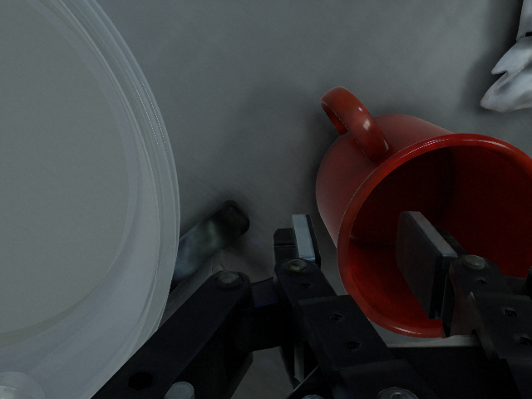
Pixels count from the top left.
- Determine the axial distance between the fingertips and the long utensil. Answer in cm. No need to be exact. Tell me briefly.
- 7 centimetres.
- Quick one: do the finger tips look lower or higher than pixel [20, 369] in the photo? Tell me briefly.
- The finger tips are higher in the photo.
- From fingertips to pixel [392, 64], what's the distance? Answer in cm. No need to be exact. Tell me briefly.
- It measures 11 centimetres.
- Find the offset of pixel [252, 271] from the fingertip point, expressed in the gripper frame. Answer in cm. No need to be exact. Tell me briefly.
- To get to pixel [252, 271]: 4 centimetres to the left, 6 centimetres down and 7 centimetres forward.
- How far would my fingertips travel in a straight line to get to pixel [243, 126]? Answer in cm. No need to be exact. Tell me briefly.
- 10 centimetres in a straight line.
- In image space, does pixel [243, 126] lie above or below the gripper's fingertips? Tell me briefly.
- Pixel [243, 126] appears above the gripper's fingertips in the camera image.
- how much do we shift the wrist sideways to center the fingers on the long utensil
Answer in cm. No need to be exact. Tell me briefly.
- 6 centimetres to the left to line up with the long utensil.
